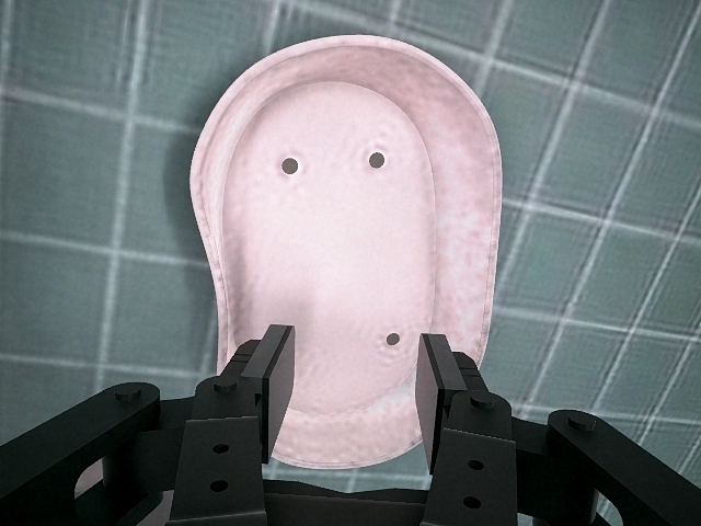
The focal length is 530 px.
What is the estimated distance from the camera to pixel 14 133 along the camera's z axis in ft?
0.56

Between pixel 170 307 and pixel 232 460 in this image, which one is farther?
pixel 170 307

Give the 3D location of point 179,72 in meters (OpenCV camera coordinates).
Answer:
(-0.056, -0.062, 0.173)

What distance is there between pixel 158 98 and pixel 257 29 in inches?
1.56

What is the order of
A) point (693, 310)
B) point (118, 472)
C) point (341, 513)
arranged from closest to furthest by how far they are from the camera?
point (341, 513), point (118, 472), point (693, 310)

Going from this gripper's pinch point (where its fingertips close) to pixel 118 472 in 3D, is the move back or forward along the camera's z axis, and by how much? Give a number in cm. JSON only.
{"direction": "back", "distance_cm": 4.7}

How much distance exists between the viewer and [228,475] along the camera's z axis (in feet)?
0.25

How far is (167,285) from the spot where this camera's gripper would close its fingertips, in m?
0.09

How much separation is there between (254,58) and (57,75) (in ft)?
0.20

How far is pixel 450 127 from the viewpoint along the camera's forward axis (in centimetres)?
18.5

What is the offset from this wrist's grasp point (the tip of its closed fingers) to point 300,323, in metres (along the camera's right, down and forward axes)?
(-0.021, -0.006, 0.061)

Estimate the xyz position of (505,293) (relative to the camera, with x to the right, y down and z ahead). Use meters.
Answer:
(0.068, 0.013, 0.232)

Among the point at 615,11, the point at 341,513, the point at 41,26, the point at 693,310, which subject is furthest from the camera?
the point at 693,310

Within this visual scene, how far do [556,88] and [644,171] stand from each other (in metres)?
0.06

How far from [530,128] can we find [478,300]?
0.229 feet

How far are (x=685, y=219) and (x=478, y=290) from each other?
0.11 meters

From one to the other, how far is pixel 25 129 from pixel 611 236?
229 millimetres

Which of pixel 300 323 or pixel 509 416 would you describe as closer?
pixel 509 416

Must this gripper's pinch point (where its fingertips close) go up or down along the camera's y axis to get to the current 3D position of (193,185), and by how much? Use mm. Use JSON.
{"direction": "up", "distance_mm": 54}

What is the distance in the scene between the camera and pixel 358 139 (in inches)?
7.50

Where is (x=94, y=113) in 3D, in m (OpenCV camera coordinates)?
(-0.083, -0.048, 0.172)

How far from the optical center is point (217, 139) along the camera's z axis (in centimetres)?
16.6

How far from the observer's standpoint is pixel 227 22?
171 millimetres

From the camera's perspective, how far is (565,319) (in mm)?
245

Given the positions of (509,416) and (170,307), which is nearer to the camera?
(509,416)

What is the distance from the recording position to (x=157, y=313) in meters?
0.20

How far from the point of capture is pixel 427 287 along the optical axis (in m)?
0.22
